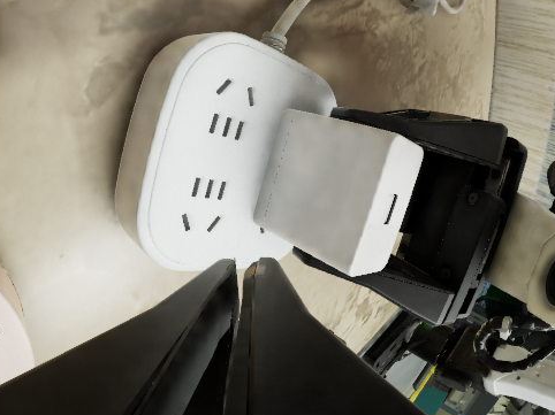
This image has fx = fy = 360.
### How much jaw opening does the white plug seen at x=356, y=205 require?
roughly 60 mm

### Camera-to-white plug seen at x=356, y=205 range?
I'd estimate 122 mm.

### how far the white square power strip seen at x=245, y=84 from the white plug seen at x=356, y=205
roughly 62 mm

